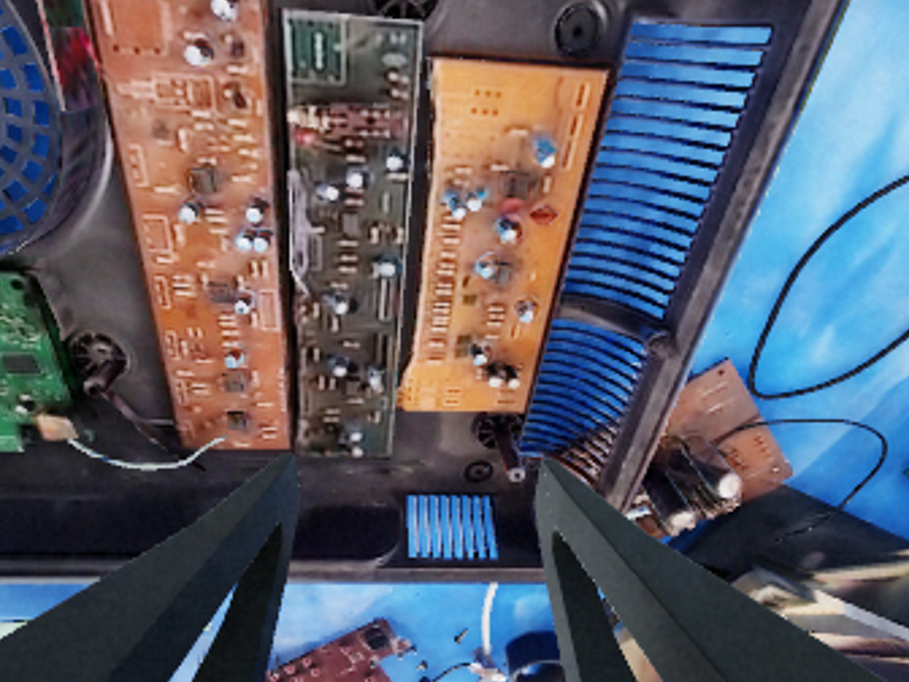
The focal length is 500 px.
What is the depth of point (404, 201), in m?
0.197
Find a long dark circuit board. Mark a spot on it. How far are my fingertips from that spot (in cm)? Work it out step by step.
Where the fingertips would meet: pixel (417, 479), depth ≈ 11.5 cm
Long dark circuit board: pixel (347, 69), depth ≈ 17.3 cm
Forward = object depth − fingertip depth = 17.3 − 11.5 = 5.8 cm
Right of the fingertips ≈ -2.2 cm
Down from the fingertips ≈ -12.5 cm
Straight-line distance = √(forward² + right² + down²) = √(5.8² + (-2.2)² + (-12.5)²) = 14.0 cm
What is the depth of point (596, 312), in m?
0.227
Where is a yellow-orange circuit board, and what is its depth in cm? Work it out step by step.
Position in the image: (491, 255)
Opposite edges: (493, 411), (517, 62)
Size in the image = √((517 − 493)² + (411 − 62)²) = 350 px
True size ≈ 15.2 cm
Depth = focal length × true size / size in the image = 500 × 15.2 / 350 = 21.7 cm
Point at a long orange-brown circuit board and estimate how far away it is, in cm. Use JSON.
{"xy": [190, 139], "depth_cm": 18.3}
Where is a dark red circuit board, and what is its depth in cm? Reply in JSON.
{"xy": [355, 667], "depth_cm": 36.6}
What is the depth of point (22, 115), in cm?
17.9
